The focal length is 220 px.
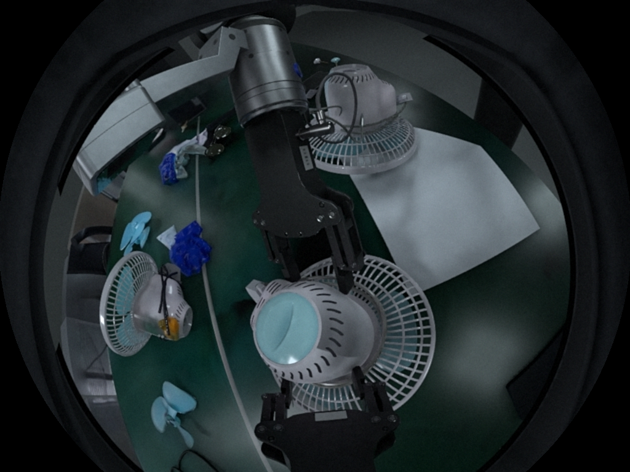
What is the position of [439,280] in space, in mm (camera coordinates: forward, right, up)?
(252, 165, -59)

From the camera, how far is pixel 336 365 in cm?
13.2

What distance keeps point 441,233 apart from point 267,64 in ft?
0.942

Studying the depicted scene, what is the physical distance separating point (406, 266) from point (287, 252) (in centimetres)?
16.6

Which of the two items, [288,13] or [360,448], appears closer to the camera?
[360,448]

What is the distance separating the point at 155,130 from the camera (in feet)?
0.230

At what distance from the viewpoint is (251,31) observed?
0.343 feet

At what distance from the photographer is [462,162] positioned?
0.973 ft

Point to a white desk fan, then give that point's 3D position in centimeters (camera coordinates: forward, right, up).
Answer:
(288, 321), at (14.1, -1.8, -5.9)

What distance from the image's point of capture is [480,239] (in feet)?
0.815

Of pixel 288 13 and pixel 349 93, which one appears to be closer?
pixel 288 13

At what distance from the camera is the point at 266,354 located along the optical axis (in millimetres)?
137

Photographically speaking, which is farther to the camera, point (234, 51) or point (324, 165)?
point (324, 165)

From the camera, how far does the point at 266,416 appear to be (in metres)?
0.112

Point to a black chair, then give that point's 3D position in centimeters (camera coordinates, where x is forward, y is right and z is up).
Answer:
(88, 254), at (72.5, -123.6, -10.2)

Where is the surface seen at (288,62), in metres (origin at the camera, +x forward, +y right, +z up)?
(0.124, -0.020, 0.127)

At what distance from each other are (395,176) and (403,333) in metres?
0.243

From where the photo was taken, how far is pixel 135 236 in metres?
0.464

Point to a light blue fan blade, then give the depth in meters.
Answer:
[181, 401], 0.286 meters

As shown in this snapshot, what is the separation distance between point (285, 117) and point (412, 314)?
22.0 centimetres
